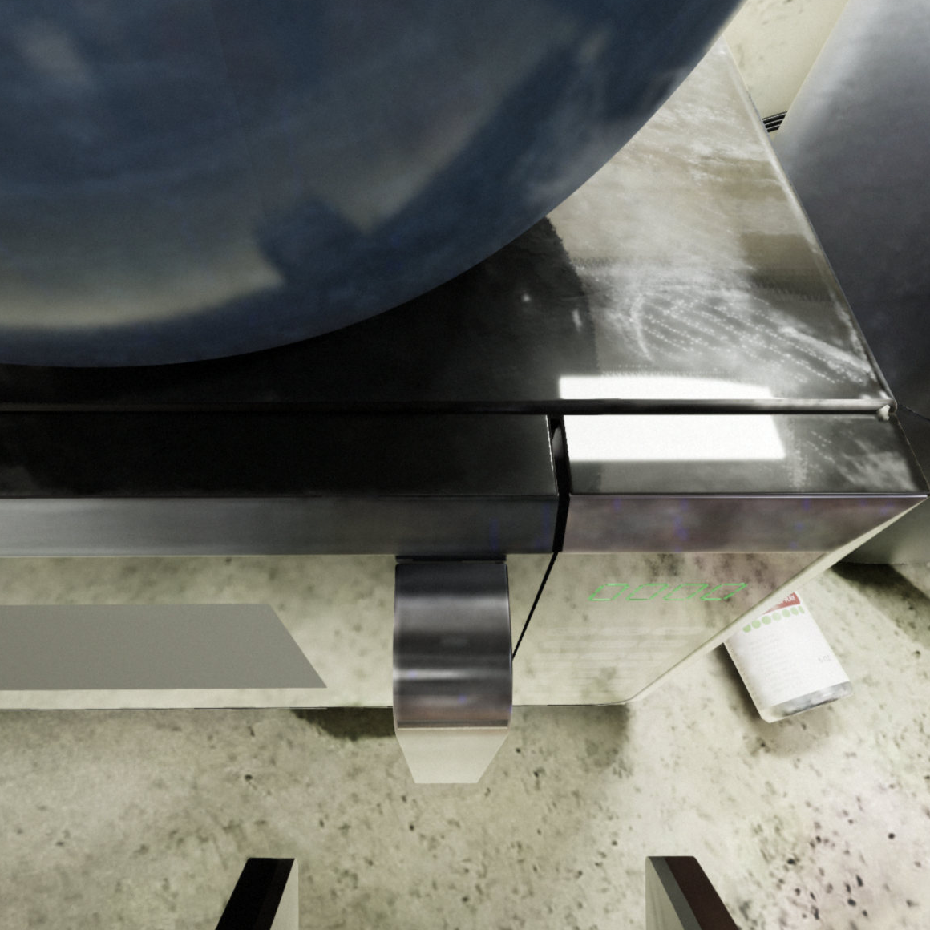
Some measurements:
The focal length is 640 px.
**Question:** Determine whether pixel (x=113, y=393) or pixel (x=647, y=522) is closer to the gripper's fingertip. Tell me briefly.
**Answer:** Pixel (x=647, y=522) is nearest.

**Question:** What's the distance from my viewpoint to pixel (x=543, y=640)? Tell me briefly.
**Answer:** Somewhere near 23.4 cm.

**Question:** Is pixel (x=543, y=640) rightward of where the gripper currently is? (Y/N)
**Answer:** Y

